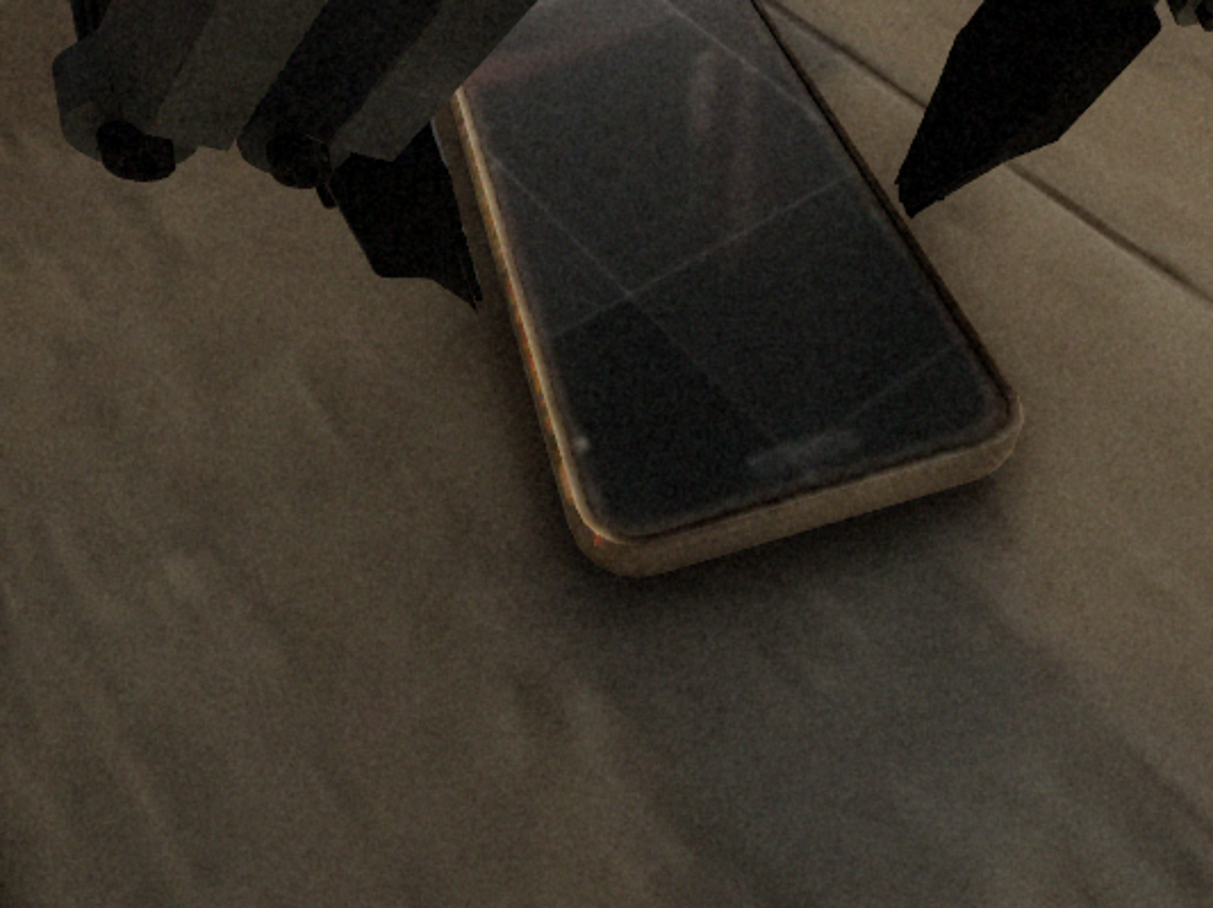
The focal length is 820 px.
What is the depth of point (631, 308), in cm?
14.2
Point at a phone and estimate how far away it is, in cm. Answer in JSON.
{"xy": [820, 392], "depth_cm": 13.5}
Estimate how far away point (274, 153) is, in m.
0.076
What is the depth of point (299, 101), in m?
0.072
